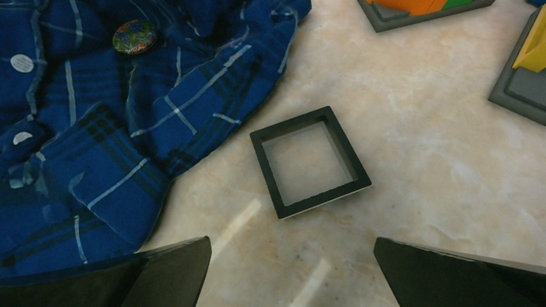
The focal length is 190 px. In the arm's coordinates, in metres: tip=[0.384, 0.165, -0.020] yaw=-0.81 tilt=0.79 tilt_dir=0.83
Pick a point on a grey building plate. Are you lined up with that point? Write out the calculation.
Grey building plate: pixel (508, 88)
Spot straight below the gripper: (290, 231)
Error right in the picture ≈ 0.181 m
Error up in the picture ≈ 0.111 m
Picture right, in the arm's axes = (cos(yaw), sin(yaw)) = (cos(-0.81), sin(-0.81)) = (0.689, -0.724)
Picture up, in the arm's axes = (-sin(yaw), cos(yaw)) = (0.724, 0.689)
Move = error right * picture right + error up * picture up = 0.181 * (0.689, -0.724) + 0.111 * (0.724, 0.689) = (0.205, -0.055) m
New position = tip + move = (0.384, 0.165) + (0.205, -0.055) = (0.589, 0.110) m
Length of the move = sqrt(0.205^2 + (-0.055)^2) = 0.212 m
Lined up (within 0.02 m)? 0.212 >= 0.02, so no
